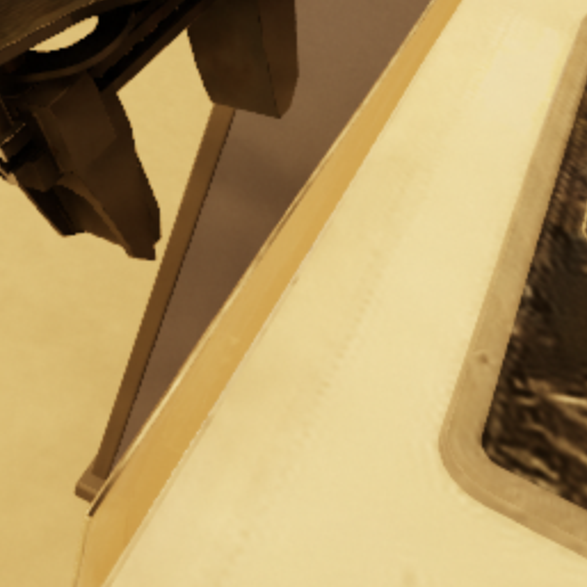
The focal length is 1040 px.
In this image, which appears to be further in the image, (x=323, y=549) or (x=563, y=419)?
(x=563, y=419)

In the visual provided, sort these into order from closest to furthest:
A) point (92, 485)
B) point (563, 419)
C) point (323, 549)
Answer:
point (323, 549) → point (563, 419) → point (92, 485)

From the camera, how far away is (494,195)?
0.307 m

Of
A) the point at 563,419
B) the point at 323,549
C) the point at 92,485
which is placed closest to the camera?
the point at 323,549

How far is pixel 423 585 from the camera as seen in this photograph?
20.1 centimetres

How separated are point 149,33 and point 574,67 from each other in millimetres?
205

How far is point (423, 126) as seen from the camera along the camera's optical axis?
32.3cm

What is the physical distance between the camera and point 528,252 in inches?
11.16

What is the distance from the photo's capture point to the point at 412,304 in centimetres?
26.0

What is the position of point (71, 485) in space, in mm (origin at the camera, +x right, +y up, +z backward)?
(-213, -183, -998)

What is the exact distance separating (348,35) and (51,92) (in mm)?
516

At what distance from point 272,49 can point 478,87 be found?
0.125 meters

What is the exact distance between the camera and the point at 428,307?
26.1 centimetres

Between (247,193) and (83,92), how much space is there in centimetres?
58.1

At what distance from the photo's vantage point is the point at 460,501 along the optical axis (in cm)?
21.9

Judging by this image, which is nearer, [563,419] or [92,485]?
[563,419]

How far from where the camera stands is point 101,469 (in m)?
0.985

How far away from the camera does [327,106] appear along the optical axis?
717mm

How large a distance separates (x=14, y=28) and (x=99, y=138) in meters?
0.027

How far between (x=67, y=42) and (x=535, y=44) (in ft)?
4.142

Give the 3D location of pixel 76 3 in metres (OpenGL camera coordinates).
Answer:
(-0.040, 0.054, -0.189)

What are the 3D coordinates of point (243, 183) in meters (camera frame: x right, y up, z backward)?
(-0.038, 0.082, -0.772)
